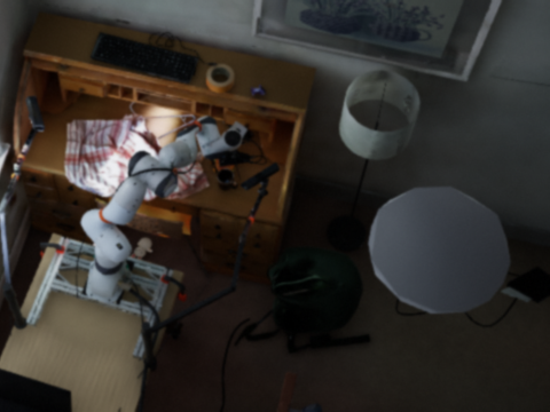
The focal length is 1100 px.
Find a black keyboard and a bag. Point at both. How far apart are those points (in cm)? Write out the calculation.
Black keyboard: at (177, 64), depth ≈ 471.5 cm
Bag: at (308, 276), depth ≈ 509.1 cm
Difference across the image ≈ 111.2 cm
Depth difference = 509.1 − 471.5 = 37.6 cm
Straight-line distance = √(difference across the image² + depth difference²) = √(111.2² + 37.6²) = 117.4 cm
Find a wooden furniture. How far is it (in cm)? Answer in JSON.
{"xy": [68, 198], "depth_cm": 521.5}
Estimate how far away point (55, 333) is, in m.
4.638
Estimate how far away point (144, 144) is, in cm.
498.0
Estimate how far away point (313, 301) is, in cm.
511.7
